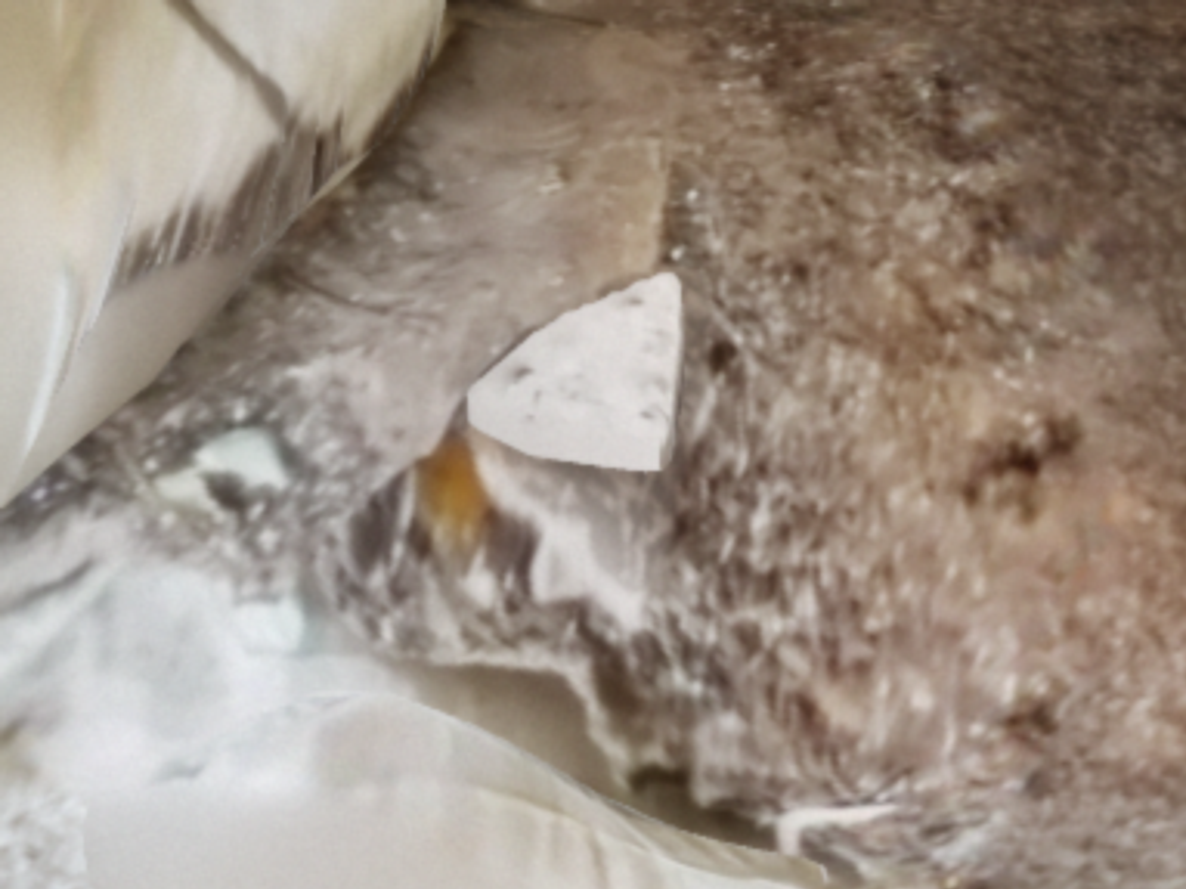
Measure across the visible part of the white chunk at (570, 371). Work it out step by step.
Real span ≈ 7.4 cm
Edge pixels: (486, 371), (684, 371)
Apparent span = 684 − 486 = 198 px
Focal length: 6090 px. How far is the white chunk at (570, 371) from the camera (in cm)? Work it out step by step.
Depth = focal length × real span / apparent span = 6090 × 7.4 / 198 = 227.6 cm
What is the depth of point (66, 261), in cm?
214.3
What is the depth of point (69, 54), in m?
2.157
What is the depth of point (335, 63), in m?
2.324
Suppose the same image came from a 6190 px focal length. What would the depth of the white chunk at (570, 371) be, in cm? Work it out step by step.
Depth = focal length × real span / apparent span = 6190 × 7.4 / 198 = 231.3 cm
